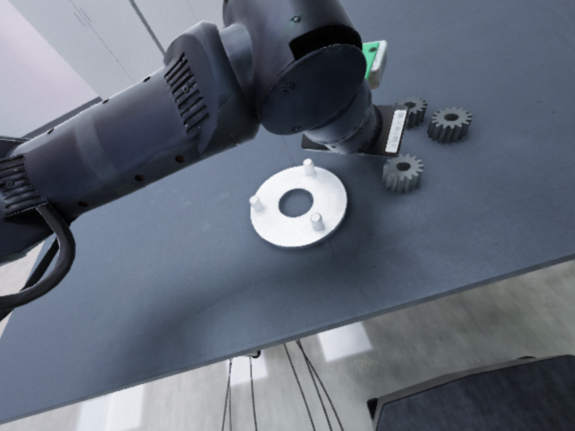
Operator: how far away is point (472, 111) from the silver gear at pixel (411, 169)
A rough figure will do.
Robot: around 6 in
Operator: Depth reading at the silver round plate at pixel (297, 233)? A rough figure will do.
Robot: around 12 in
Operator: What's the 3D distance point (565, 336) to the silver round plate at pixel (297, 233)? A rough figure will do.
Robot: around 46 in
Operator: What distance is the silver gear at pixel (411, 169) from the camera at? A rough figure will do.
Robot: around 11 in
